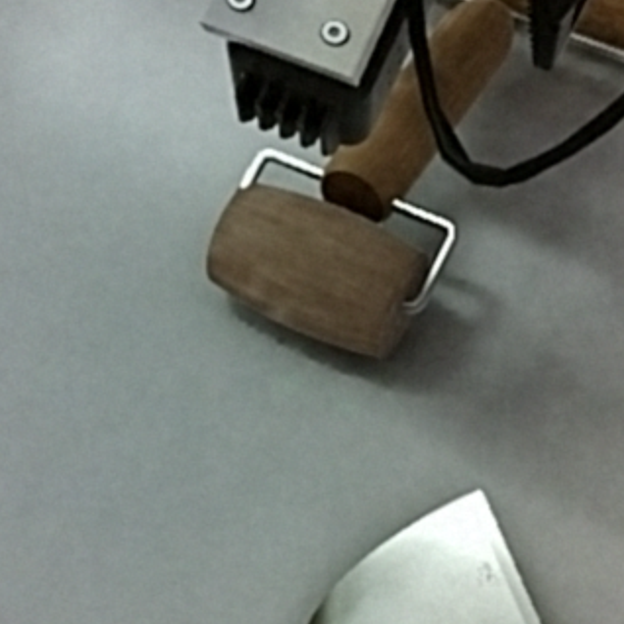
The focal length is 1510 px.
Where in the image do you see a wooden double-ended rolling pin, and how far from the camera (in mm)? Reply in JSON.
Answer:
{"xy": [277, 232], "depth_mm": 421}

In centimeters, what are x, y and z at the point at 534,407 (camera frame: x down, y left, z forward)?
(2.7, -6.3, 42.9)

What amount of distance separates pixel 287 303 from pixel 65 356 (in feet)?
0.228

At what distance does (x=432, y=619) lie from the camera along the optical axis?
375mm

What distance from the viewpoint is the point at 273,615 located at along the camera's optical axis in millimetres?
393

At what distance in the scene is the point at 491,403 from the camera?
0.430m

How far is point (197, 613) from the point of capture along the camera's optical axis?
0.394m

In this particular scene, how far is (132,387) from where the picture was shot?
0.435 metres

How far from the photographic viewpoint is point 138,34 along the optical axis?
0.518 m

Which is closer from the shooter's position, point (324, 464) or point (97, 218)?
point (324, 464)

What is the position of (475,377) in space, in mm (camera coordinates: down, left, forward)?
(19, -47, 435)

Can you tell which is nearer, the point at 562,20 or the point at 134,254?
the point at 562,20

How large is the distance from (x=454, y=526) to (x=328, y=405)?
63mm

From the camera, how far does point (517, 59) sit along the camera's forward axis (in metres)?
0.509

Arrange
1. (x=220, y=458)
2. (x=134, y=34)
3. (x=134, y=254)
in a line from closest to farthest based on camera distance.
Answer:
1. (x=220, y=458)
2. (x=134, y=254)
3. (x=134, y=34)

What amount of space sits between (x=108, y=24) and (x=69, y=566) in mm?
205

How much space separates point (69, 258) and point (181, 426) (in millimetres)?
71

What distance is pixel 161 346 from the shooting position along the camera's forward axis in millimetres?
443
